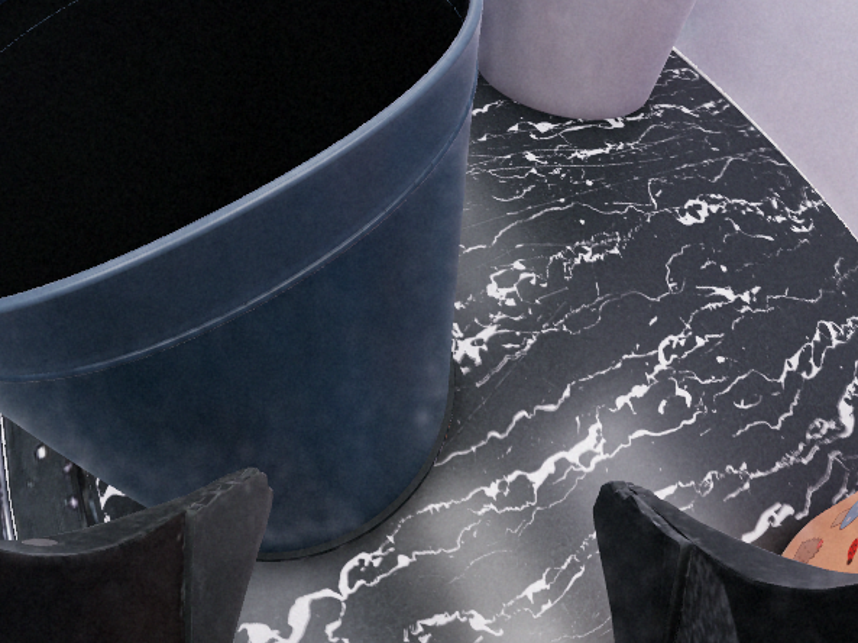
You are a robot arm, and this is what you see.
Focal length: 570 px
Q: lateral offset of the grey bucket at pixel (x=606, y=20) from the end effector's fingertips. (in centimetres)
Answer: right: 11.2
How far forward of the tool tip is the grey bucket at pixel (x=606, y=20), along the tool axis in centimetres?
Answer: 40.7
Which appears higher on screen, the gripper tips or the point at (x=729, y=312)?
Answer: the point at (x=729, y=312)
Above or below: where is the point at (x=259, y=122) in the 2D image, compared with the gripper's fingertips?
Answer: above
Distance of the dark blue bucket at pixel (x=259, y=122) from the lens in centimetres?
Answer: 29.2
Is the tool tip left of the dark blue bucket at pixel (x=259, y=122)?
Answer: no
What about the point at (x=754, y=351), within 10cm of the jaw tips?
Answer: no
